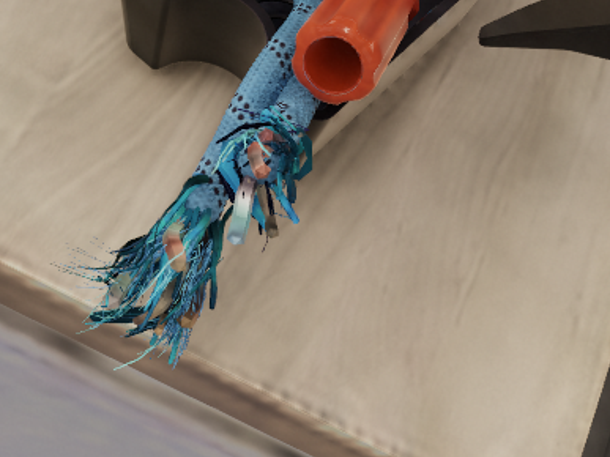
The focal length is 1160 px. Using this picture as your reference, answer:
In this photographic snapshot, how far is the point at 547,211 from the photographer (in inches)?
18.62

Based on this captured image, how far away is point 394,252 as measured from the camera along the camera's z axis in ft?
1.462

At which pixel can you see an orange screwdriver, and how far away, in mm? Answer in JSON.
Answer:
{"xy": [330, 63], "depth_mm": 385}

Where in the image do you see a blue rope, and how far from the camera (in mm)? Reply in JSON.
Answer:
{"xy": [172, 303], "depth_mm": 345}

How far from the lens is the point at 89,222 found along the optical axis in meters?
0.420

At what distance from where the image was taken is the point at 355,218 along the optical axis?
1.471ft

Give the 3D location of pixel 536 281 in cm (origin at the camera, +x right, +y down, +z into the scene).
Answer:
(9.2, 2.1, 45.6)

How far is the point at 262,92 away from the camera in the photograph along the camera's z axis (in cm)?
37.3

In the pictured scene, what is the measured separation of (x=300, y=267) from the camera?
17.03 inches

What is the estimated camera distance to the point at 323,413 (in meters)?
0.407

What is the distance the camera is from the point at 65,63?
449 millimetres

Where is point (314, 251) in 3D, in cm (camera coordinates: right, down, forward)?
(0.4, 0.9, 43.7)

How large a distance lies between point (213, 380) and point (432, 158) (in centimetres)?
13.0
